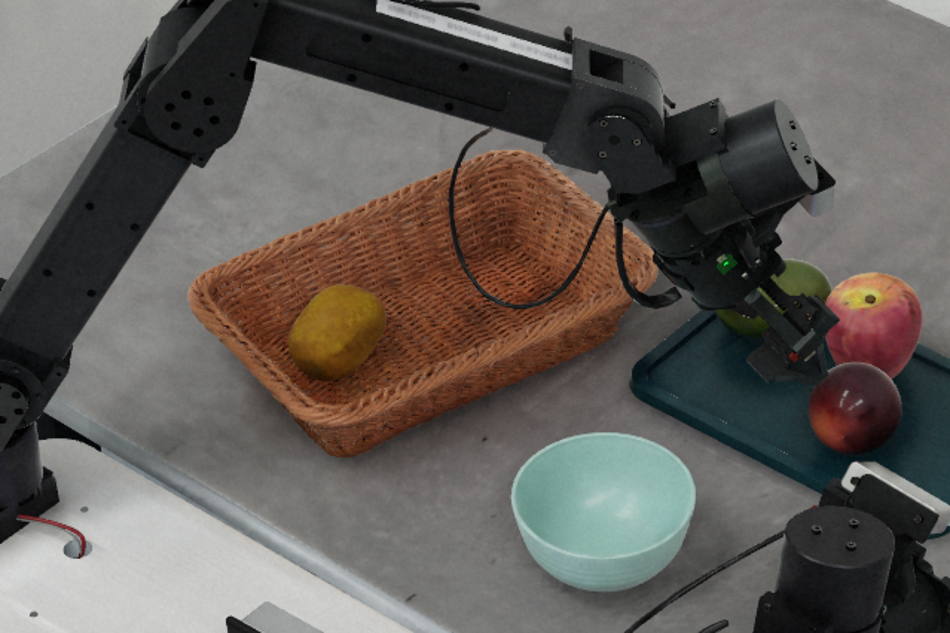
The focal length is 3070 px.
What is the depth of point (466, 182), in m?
2.256
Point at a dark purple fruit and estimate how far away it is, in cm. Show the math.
Position in the image: (870, 422)
Opposite edges: (808, 409), (902, 409)
Size in pixels = 902 − 808 = 94 px
Actual size ≈ 6.4 cm
Depth = focal length × actual size ÷ size in pixels = 3070 × 6.4 ÷ 94 = 209.0 cm
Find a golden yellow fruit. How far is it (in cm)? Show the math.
Position in the image: (317, 348)
Opposite edges: (305, 374), (367, 291)
Size in pixels = √((367 − 305)² + (374 − 291)²) = 104 px
Actual size ≈ 7.2 cm
Depth = focal length × actual size ÷ size in pixels = 3070 × 7.2 ÷ 104 = 212.5 cm
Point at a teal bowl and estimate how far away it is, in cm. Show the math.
Position in the image: (620, 492)
Opposite edges: (513, 511), (692, 511)
Size in pixels = 692 − 513 = 179 px
Actual size ≈ 11.6 cm
Depth = focal length × actual size ÷ size in pixels = 3070 × 11.6 ÷ 179 = 198.9 cm
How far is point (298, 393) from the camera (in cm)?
205.6
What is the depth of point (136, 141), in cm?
183.9
